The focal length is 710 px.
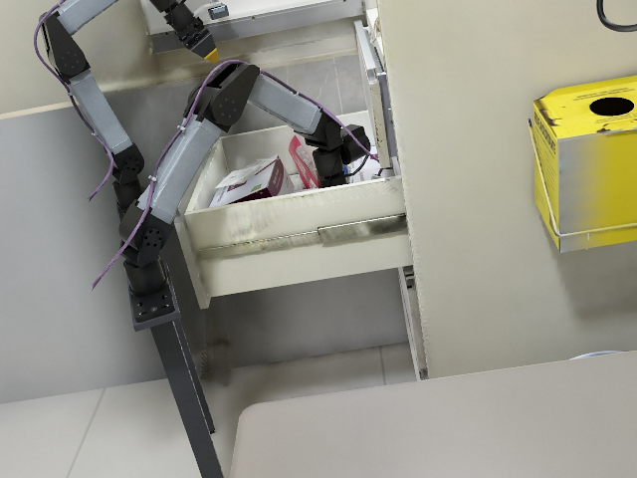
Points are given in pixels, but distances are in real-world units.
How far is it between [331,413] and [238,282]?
922 mm

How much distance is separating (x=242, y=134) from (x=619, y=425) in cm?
144.8

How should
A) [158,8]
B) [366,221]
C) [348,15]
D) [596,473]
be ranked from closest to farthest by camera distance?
[596,473] → [366,221] → [158,8] → [348,15]

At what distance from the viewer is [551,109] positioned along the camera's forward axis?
1226 millimetres

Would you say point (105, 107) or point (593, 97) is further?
point (105, 107)

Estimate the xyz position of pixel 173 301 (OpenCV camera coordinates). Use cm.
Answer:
(-25.6, 11.0, 125.1)

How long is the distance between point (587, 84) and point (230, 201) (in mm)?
746

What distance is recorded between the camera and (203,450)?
1446 millimetres

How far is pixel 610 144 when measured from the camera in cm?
113.7

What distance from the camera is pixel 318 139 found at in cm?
142.3

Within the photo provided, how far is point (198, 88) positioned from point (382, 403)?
850 mm

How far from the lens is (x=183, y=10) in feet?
5.19

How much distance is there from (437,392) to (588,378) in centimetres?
12.5

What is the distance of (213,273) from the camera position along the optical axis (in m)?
1.50

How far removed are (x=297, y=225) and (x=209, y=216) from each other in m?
0.18

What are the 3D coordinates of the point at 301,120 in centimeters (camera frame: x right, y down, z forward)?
(-3.4, -23.0, 137.9)

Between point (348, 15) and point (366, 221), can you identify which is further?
point (348, 15)

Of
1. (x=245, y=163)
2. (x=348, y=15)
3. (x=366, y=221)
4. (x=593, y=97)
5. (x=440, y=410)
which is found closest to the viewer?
(x=440, y=410)

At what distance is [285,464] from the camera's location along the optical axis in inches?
22.15

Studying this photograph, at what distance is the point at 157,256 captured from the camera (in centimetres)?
124.2

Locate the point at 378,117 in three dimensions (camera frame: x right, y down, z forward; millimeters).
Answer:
(113, -229, 1325)

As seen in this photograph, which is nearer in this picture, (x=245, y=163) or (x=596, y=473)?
(x=596, y=473)

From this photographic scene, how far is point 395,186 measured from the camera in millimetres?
1409
